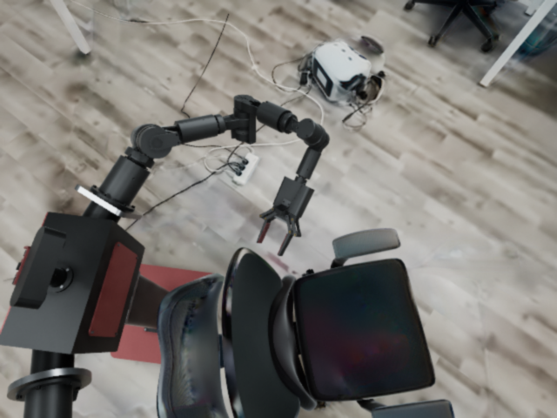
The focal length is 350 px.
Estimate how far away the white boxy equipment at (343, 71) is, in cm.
226.2
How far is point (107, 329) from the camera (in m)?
0.913
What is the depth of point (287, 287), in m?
1.260
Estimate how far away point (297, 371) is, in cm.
137.9
